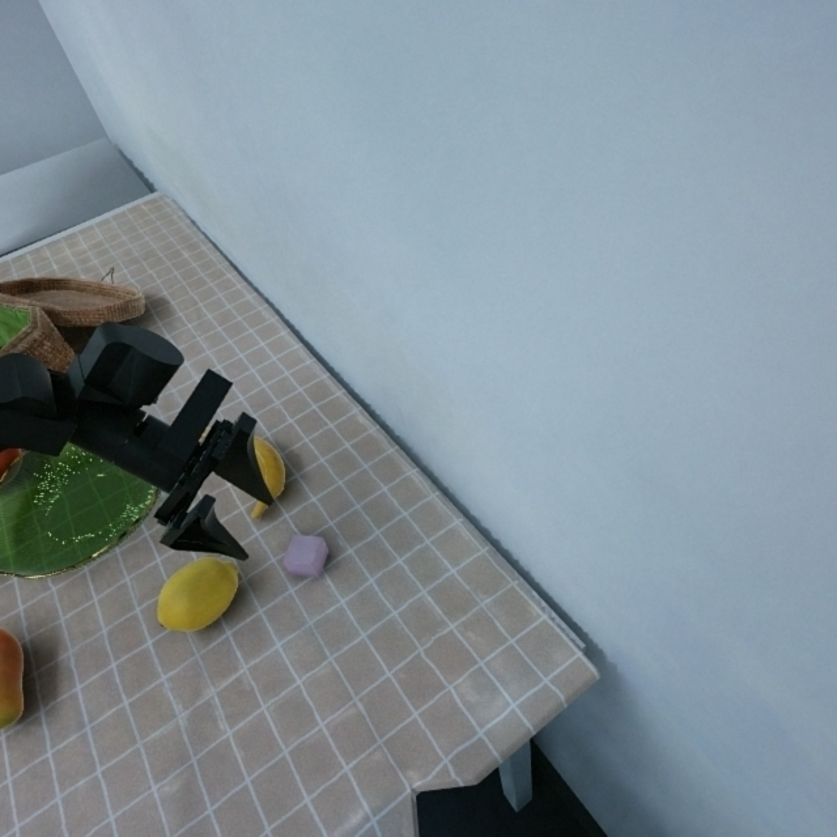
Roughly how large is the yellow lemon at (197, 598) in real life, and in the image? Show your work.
Actual span ≈ 7.1 cm
Endpoints: (197, 559), (197, 630)
Span in pixels = 630 − 559 = 71 px
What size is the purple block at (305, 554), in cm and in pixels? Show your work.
Actual span ≈ 4.5 cm
Endpoints: (299, 575), (312, 536)
Span in pixels = √((312 − 299)² + (575 − 536)²) = 41 px
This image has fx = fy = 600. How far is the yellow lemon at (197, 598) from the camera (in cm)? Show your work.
Depth = focal length × actual span ÷ span in pixels = 600 × 7.1 ÷ 71 = 60.0 cm
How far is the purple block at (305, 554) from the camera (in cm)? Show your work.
Depth = focal length × actual span ÷ span in pixels = 600 × 4.5 ÷ 41 = 65.9 cm
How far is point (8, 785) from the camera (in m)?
0.57
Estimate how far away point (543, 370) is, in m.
0.42
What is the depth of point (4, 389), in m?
0.47
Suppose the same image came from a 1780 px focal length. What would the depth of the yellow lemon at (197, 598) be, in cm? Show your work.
Depth = focal length × actual span ÷ span in pixels = 1780 × 7.1 ÷ 71 = 178.0 cm
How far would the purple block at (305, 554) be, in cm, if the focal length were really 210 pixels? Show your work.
Depth = focal length × actual span ÷ span in pixels = 210 × 4.5 ÷ 41 = 23.0 cm
